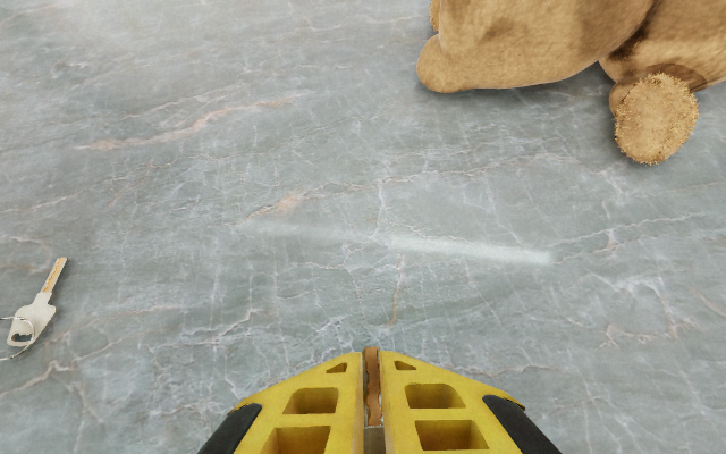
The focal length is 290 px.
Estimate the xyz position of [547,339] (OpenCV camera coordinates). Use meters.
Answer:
(0.092, 0.057, 0.147)

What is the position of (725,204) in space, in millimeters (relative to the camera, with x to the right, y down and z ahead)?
(216, -13, 175)

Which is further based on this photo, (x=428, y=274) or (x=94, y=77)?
(x=94, y=77)

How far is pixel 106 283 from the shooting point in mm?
176

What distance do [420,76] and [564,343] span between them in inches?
7.97

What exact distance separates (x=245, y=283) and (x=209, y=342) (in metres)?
0.035

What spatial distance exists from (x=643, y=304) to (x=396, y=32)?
0.280 metres

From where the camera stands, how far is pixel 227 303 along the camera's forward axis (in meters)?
0.166

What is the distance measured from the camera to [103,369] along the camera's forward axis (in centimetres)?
15.4

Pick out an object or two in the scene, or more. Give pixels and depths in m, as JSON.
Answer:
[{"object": "silver key", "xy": [26, 324], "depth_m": 0.165}]

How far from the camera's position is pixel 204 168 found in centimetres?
21.3

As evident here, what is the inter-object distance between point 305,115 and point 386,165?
81 mm

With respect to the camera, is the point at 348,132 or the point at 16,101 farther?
the point at 16,101

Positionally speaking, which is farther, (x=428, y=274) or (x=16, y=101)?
(x=16, y=101)

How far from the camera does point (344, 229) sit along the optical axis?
183 millimetres

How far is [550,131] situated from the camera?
0.688 ft

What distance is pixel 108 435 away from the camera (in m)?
0.140

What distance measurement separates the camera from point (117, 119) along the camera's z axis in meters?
0.243
